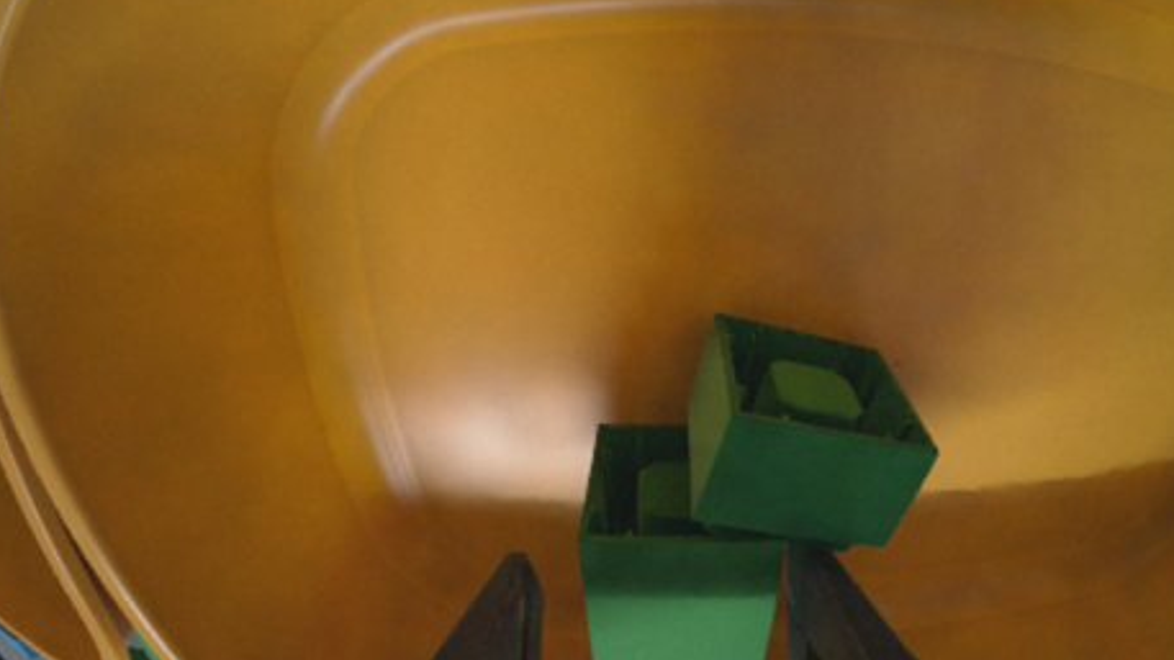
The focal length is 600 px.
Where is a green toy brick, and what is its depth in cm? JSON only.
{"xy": [694, 597], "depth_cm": 9.1}
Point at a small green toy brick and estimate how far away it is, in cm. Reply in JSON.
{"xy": [751, 440], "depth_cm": 7.7}
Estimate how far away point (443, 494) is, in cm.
12.7
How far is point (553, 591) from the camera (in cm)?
13.7
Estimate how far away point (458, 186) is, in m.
0.10
